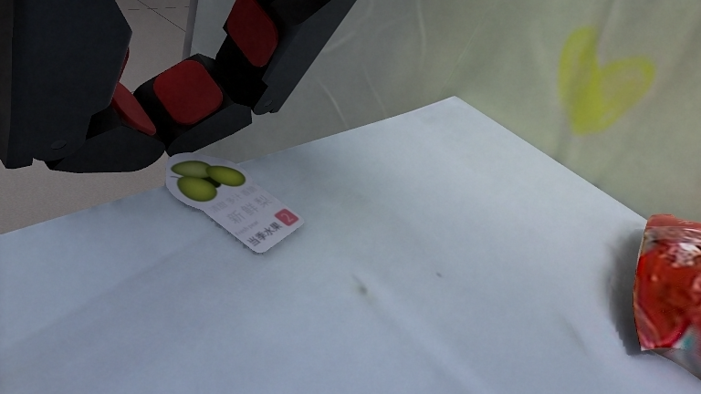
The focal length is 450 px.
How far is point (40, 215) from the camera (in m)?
1.07
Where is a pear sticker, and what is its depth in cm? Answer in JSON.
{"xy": [188, 171], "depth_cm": 22.8}
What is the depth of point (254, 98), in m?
0.26
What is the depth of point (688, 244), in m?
0.27
